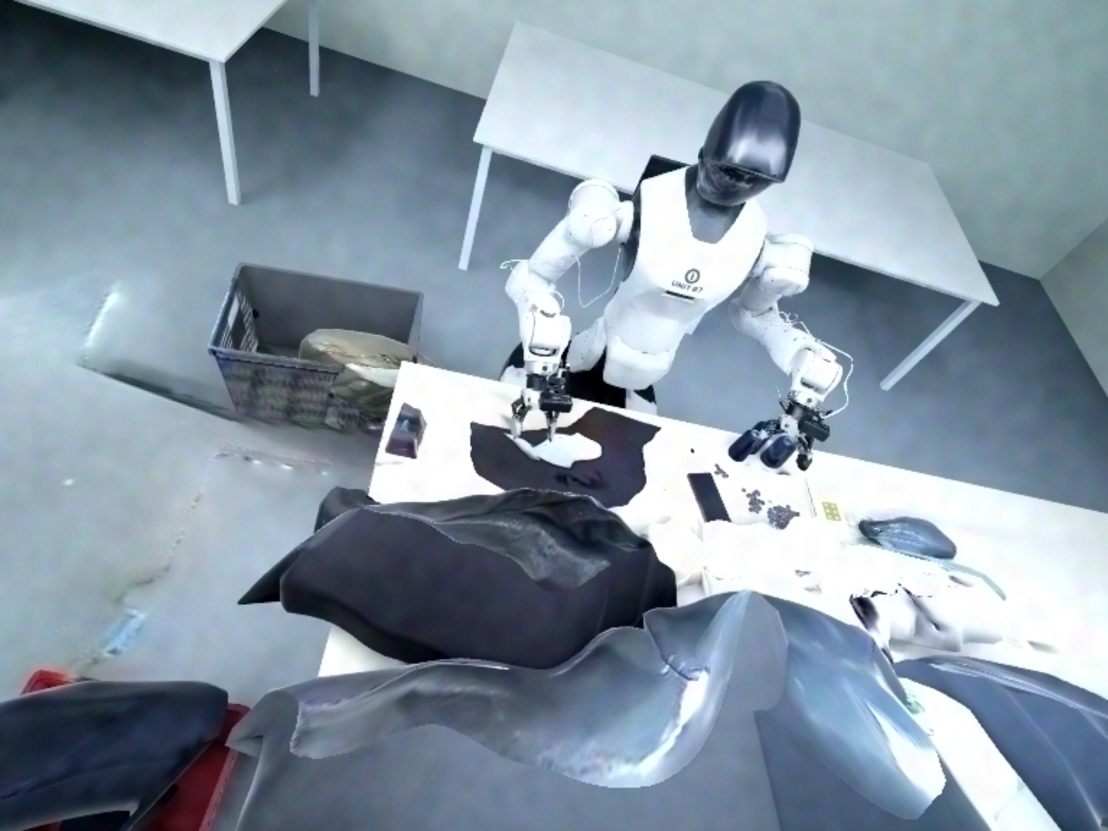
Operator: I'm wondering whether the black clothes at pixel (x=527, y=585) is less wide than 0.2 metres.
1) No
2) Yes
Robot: 1
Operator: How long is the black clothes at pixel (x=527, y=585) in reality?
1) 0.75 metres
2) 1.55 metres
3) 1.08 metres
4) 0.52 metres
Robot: 1
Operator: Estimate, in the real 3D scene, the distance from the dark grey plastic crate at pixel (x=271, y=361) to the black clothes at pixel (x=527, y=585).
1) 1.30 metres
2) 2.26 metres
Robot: 1
